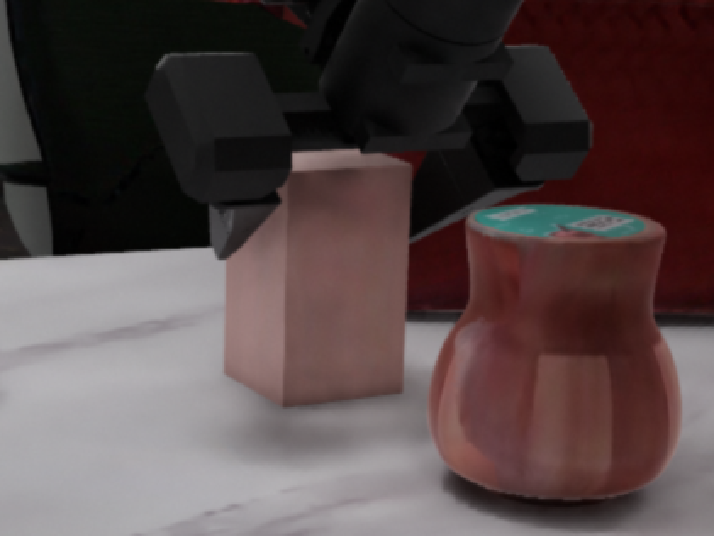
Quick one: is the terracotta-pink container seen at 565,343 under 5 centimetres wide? No
